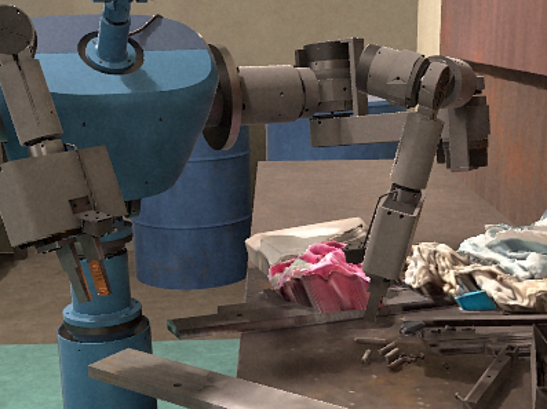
[INFO] nearest pick (the beige cloth at (471, 274), the spot at pixel (65, 351)): The beige cloth at (471, 274)
[INFO] distance from the beige cloth at (471, 274) to the spot at pixel (447, 260): 0.05 m
[INFO] sensor-to-spot at pixel (447, 260) distance: 1.22 m
[INFO] the spot at pixel (269, 168) observed depth: 2.36 m
[INFO] which farther the spot at pixel (368, 329) or the spot at pixel (469, 0): The spot at pixel (469, 0)
